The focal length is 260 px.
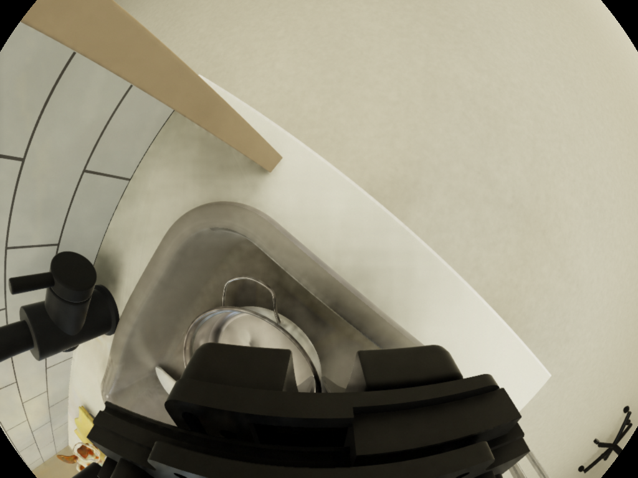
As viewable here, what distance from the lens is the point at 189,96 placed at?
1.72 inches

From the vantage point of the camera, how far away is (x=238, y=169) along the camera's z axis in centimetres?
11.3

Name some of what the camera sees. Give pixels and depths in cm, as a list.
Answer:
- black tap [65, 276]: 8.0 cm

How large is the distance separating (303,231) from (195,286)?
99 millimetres

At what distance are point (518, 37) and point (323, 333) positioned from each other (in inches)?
56.22

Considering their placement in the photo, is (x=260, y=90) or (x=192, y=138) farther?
(x=260, y=90)

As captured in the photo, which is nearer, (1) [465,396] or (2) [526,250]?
(1) [465,396]

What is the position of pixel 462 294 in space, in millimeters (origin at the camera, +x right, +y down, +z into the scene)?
(66, 25, 102)

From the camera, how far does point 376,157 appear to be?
76.3 cm

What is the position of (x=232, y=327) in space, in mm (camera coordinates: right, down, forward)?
(-62, 64, 168)

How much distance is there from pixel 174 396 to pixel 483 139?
974 mm

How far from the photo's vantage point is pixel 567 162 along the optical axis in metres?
0.65

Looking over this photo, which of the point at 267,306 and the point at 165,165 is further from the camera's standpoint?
the point at 267,306

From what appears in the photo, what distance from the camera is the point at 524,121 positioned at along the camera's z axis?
0.68m

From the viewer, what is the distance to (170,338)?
0.584 ft

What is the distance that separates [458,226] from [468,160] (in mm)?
227

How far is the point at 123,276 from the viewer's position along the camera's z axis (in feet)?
0.41

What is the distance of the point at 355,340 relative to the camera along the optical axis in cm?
17.4
